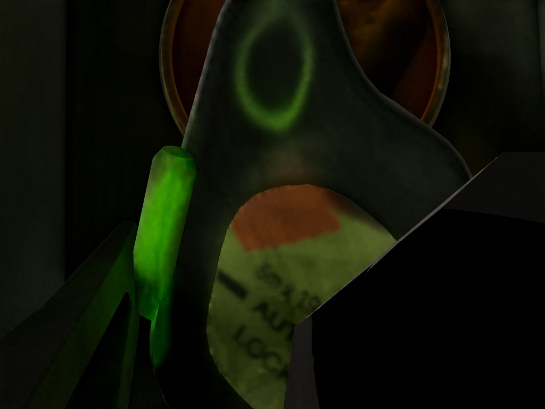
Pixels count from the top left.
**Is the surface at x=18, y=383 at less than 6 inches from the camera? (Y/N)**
Y.

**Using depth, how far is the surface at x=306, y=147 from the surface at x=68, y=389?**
2.1 inches.

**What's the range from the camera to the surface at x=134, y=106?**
6.9 inches.

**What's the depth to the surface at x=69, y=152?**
6.8 inches.

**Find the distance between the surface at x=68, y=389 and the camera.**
3.8 inches.

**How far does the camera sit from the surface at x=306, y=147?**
4.3 inches.

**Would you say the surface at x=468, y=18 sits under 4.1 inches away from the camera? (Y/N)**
N.

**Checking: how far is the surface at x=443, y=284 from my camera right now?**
0.9 inches.

